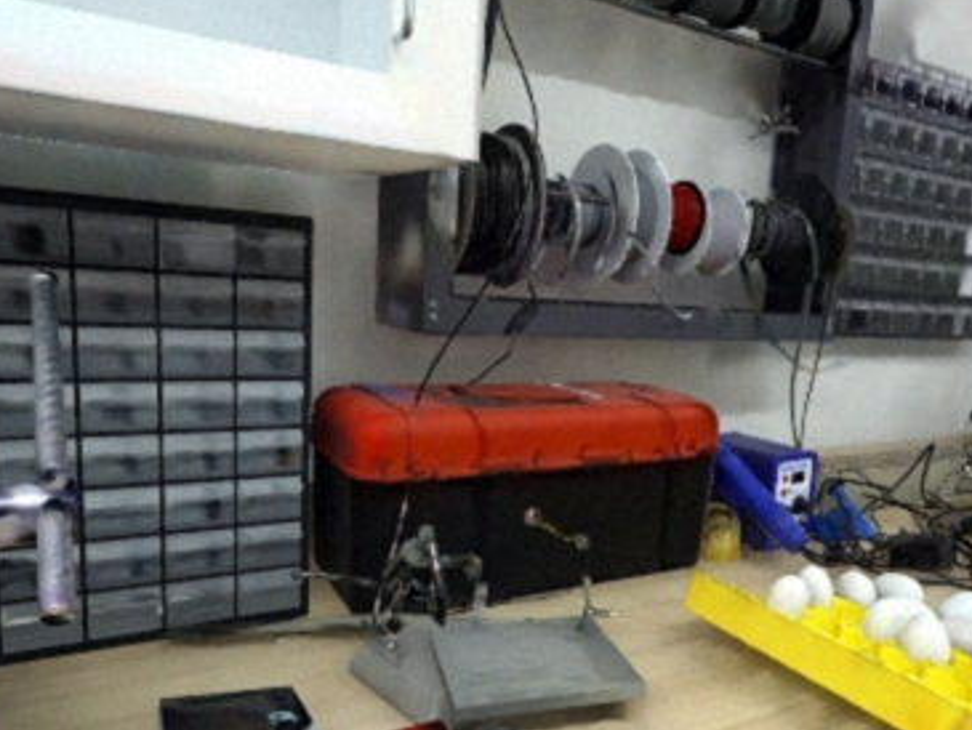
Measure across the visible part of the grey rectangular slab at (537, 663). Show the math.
True size ≈ 15.9 cm
Edges: (439, 676), (622, 653)
Size in the image = sqrt((622 - 439)^2 + (676 - 653)^2) = 184 px
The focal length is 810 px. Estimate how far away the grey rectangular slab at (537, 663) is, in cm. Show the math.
Distance from the camera = focal length * true size / size in the image = 810 * 15.9 / 184 = 70.0 cm
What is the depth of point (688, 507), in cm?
101.1
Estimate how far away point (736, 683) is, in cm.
74.9
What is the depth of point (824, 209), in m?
1.109
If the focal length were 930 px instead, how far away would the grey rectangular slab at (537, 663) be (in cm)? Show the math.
Distance from the camera = focal length * true size / size in the image = 930 * 15.9 / 184 = 80.4 cm
